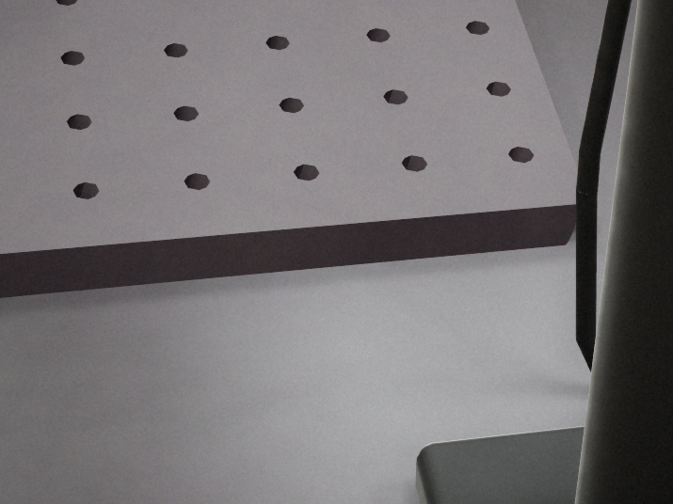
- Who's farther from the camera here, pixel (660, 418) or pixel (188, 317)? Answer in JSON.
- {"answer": "pixel (188, 317)"}
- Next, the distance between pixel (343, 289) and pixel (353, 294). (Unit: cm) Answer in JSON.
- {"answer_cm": 0.3}
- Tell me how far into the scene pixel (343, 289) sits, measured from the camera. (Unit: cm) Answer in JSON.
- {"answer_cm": 47.6}
